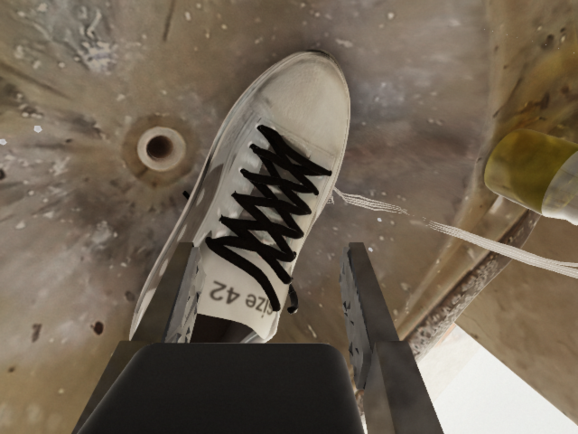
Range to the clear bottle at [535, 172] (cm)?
Looks like 27.6 cm.
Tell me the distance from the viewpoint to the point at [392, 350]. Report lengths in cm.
About 7.9 cm from the camera.
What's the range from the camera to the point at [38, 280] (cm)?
The depth is 29.2 cm.
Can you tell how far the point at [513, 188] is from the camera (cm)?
The camera is 29.3 cm from the point at [513, 188].
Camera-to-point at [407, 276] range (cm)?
About 35.5 cm from the camera.
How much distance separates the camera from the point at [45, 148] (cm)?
The camera is 27.5 cm from the point at [45, 148].
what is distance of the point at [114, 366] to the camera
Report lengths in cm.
I'd estimate 7.6 cm.
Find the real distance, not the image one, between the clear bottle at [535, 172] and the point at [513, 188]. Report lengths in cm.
2.1 cm or so.
